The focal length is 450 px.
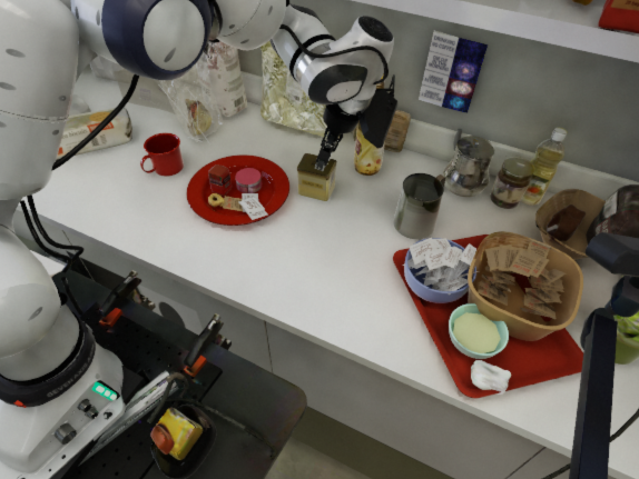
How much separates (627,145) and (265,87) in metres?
0.94

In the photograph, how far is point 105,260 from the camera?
3.881 ft

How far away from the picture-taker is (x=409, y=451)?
1.16m

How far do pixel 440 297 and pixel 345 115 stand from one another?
40.6 cm

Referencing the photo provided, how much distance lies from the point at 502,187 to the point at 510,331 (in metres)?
0.39

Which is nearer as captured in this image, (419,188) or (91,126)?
(419,188)

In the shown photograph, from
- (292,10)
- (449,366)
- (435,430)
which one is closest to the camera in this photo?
(292,10)

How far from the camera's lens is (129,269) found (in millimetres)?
1150

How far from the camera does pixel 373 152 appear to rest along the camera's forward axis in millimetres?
1153

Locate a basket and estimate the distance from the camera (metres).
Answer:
(559, 270), 0.937 metres

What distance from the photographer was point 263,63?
129.1 cm

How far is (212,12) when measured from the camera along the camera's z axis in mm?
484

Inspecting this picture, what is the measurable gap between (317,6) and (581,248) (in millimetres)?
874

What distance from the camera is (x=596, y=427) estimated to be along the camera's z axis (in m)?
0.44

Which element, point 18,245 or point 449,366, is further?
point 449,366

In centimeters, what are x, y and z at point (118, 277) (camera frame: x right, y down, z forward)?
(-53.9, 10.1, 122.4)

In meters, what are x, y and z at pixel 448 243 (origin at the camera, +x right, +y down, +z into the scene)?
(0.273, 0.009, 0.956)

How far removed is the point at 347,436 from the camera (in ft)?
4.20

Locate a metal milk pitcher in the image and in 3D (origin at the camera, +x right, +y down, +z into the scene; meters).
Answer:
(423, 190), at (0.249, -0.117, 1.075)
